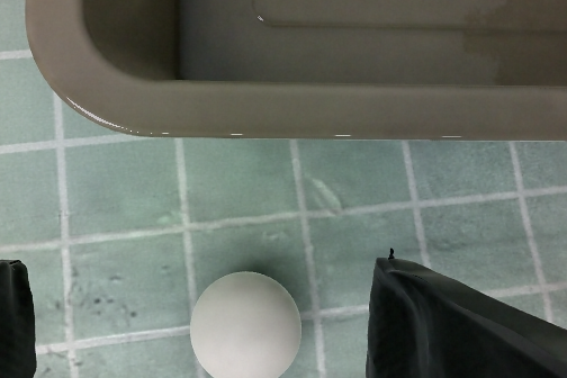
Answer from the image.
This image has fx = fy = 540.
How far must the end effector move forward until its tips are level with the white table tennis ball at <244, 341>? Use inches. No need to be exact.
Around 3 inches to go.
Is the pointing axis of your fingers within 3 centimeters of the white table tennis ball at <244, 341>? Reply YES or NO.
NO
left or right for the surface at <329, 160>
The surface at <329, 160>? right.
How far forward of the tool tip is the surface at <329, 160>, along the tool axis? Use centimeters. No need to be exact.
About 14 centimeters, forward only.
